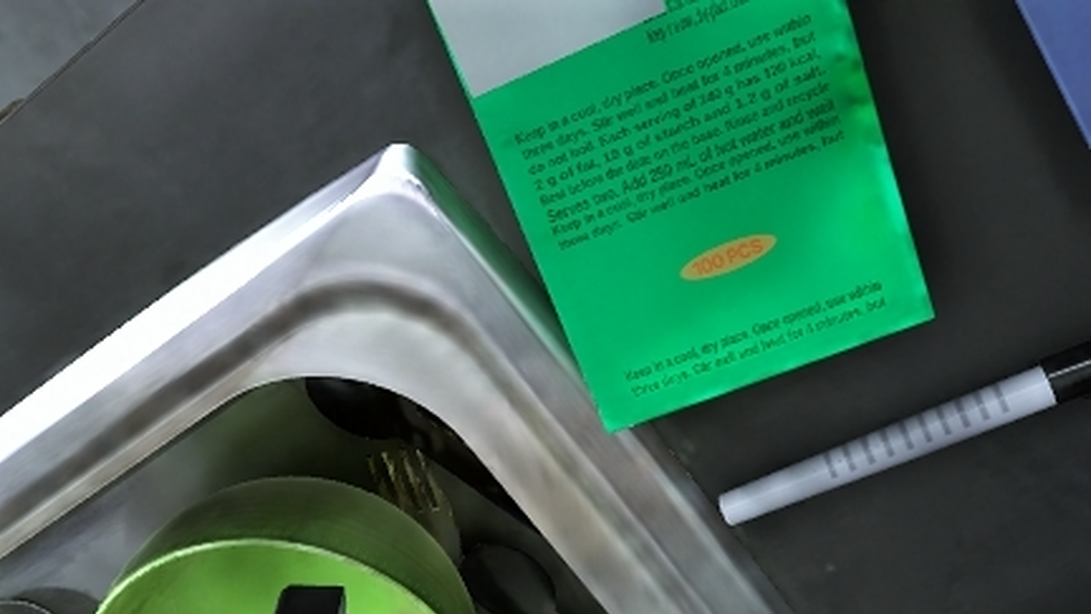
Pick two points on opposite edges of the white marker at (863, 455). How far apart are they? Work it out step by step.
Actual size ≈ 8.6 cm
Endpoints: (722, 510), (1050, 384)
Size in the image = √((1050 − 722)² + (510 − 384)²) = 351 px
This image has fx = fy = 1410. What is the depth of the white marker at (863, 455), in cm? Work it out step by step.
Depth = focal length × actual size / size in the image = 1410 × 8.6 / 351 = 34.5 cm
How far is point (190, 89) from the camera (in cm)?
34.0
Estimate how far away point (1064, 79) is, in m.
0.298
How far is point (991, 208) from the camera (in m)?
0.336
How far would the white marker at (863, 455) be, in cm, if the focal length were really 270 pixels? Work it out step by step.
Depth = focal length × actual size / size in the image = 270 × 8.6 / 351 = 6.6 cm
